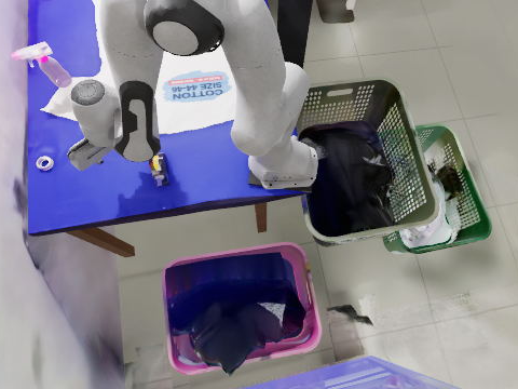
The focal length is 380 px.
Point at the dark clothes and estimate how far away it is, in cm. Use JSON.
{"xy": [216, 302], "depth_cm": 137.5}
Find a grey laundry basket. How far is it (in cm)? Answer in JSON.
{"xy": [421, 217], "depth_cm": 134.6}
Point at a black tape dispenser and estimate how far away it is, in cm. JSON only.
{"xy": [162, 169], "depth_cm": 115.4}
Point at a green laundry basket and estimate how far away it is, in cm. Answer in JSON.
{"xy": [484, 231], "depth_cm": 175.7}
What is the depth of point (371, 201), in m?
1.53
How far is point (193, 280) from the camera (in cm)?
145.7
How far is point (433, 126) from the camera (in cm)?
187.1
